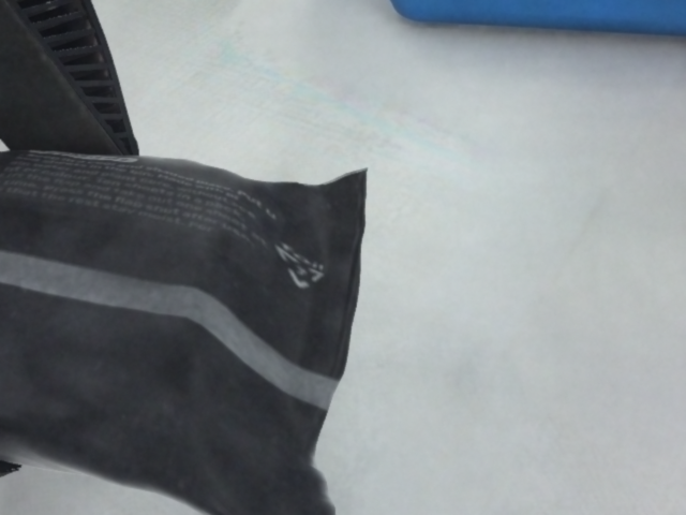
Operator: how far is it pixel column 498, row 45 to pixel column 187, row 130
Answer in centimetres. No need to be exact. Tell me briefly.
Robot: 13 centimetres or so.
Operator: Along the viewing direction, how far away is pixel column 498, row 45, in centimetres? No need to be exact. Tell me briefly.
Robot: Close to 32 centimetres.
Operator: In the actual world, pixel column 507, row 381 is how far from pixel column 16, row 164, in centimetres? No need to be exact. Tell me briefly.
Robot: Roughly 14 centimetres in a straight line.
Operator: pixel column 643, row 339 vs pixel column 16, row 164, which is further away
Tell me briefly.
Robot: Pixel column 643, row 339, it's more distant.
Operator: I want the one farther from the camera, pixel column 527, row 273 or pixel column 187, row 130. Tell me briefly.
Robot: Pixel column 187, row 130, it's more distant.
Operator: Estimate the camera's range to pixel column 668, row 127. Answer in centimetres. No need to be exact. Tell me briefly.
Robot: Looks like 29 centimetres.
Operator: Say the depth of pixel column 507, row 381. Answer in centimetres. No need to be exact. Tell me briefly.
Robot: I'd estimate 22 centimetres.
